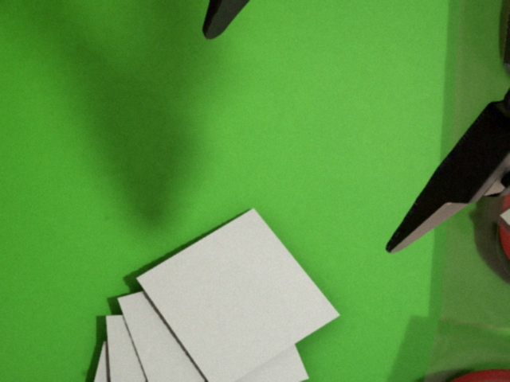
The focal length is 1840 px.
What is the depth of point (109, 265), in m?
0.614
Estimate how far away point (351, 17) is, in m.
0.661
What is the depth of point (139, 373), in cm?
59.0
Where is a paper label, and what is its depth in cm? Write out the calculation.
Pixel: (249, 270)
Edges: (176, 335), (296, 260)
Size in pixels = √((296 - 176)² + (335 - 260)²) = 142 px
Real size ≈ 4.9 cm
Depth = focal length × real size / size in pixels = 1840 × 4.9 / 142 = 63.5 cm
